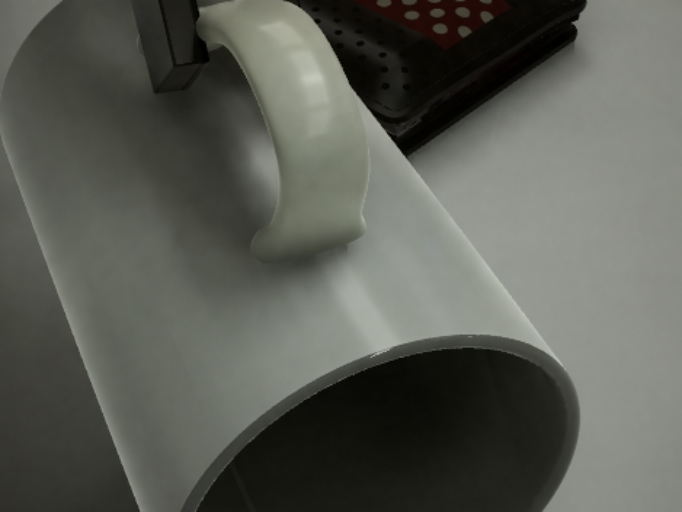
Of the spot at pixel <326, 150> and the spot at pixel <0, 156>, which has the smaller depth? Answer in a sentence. The spot at pixel <326, 150> sits closer.
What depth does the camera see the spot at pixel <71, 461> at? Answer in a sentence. It's roughly 498 millimetres from the lens.
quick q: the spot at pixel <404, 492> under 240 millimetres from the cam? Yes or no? No
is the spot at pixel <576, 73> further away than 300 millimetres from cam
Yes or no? Yes
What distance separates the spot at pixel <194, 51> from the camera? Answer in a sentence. It's 401 millimetres away.
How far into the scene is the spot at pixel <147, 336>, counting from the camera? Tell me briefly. Roughly 403 millimetres.
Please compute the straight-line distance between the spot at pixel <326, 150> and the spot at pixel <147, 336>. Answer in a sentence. It's about 56 millimetres.
